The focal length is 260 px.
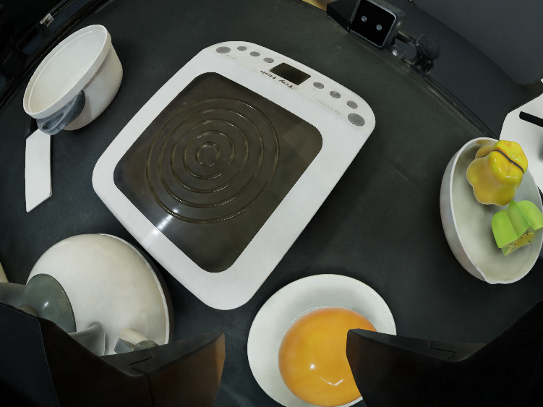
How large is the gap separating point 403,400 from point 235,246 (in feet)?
0.390

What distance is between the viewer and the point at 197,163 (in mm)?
163

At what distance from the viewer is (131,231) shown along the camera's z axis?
0.154m

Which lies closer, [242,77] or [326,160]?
[326,160]

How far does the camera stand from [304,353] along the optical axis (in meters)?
0.114

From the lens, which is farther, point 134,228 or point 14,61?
point 14,61

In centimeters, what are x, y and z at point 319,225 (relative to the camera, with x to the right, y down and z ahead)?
(3.4, 1.6, 18.2)

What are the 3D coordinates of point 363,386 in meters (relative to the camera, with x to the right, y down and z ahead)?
(0.028, 0.055, 0.062)

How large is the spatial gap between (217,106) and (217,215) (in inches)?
3.10

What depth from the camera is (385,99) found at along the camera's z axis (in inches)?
8.13

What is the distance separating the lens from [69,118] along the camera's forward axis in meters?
0.175

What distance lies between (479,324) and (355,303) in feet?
0.393

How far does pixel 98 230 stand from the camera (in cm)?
19.1

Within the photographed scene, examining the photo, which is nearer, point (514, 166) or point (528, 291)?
point (514, 166)

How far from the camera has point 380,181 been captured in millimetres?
187

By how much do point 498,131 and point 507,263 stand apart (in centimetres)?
48.6

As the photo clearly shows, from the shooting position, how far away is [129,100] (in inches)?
8.85
